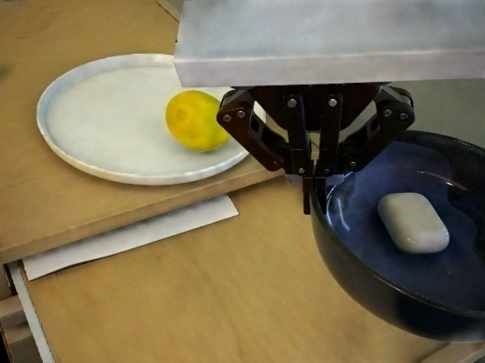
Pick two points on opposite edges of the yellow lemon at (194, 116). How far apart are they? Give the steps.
Real span ≈ 6.7 cm
Opposite edges: (187, 91), (204, 151)
Apparent span = √((204 − 187)² + (151 − 91)²) = 62 px
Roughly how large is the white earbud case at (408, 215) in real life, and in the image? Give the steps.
Real span ≈ 5.6 cm
Opposite edges: (395, 193), (431, 253)
Apparent span = √((431 − 395)² + (253 − 193)²) = 70 px
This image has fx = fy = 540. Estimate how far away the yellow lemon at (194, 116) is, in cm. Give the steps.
Depth = focal length × real span ÷ apparent span = 540 × 6.7 ÷ 62 = 58.4 cm
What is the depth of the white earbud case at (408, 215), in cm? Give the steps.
Depth = focal length × real span ÷ apparent span = 540 × 5.6 ÷ 70 = 43.2 cm
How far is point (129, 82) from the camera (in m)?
0.70
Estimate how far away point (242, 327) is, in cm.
48.1
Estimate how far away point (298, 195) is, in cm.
62.9
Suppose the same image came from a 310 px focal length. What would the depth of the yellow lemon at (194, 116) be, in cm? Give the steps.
Depth = focal length × real span ÷ apparent span = 310 × 6.7 ÷ 62 = 33.5 cm
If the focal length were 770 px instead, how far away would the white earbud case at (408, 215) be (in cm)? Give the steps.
Depth = focal length × real span ÷ apparent span = 770 × 5.6 ÷ 70 = 61.6 cm
